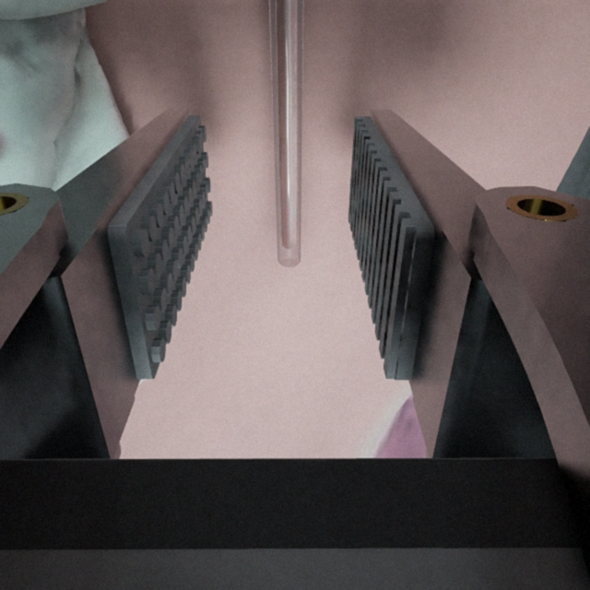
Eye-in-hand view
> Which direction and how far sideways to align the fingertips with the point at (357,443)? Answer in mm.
From here, 27 millimetres to the right.
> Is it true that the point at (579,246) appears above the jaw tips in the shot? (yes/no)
No.
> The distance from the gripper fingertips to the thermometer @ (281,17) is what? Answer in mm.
I estimate 37 millimetres.
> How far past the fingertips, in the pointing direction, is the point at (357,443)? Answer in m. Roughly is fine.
0.03 metres or so.
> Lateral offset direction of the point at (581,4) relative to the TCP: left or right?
Right for the point at (581,4).
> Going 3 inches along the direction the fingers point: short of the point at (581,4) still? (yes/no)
No.
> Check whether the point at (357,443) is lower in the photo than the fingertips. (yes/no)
Yes.
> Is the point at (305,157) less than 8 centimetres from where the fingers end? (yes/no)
Yes.
